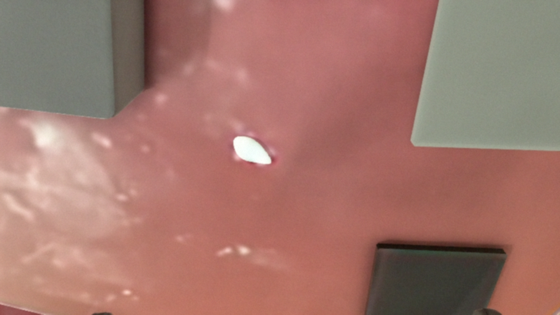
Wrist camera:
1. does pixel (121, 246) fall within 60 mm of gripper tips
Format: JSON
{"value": false}
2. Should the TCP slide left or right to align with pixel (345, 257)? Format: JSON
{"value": "right"}
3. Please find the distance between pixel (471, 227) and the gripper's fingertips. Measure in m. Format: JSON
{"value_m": 0.084}
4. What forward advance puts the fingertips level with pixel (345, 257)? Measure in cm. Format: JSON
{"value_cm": 4.8}
